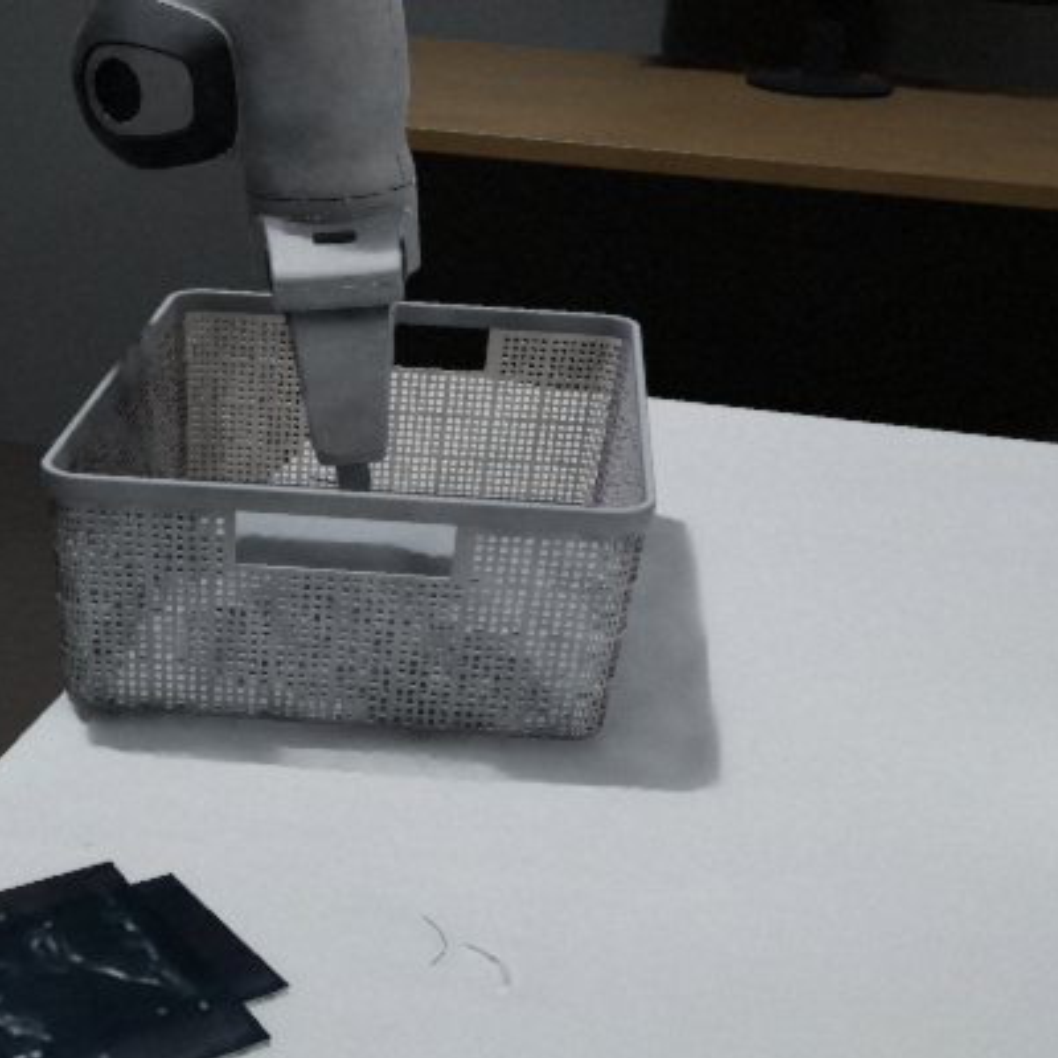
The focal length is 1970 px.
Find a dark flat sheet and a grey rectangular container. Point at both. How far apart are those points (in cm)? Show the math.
Dark flat sheet: pixel (59, 1009), depth ≈ 77.3 cm
Grey rectangular container: pixel (485, 583), depth ≈ 96.6 cm
Difference in the image plane ≈ 24.0 cm
Depth difference = 96.6 − 77.3 = 19.3 cm
Straight-line distance = √(difference in the image plane² + depth difference²) = √(24.0² + 19.3²) = 30.8 cm
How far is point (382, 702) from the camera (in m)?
1.001
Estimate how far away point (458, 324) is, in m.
1.278
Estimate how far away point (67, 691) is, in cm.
101.6
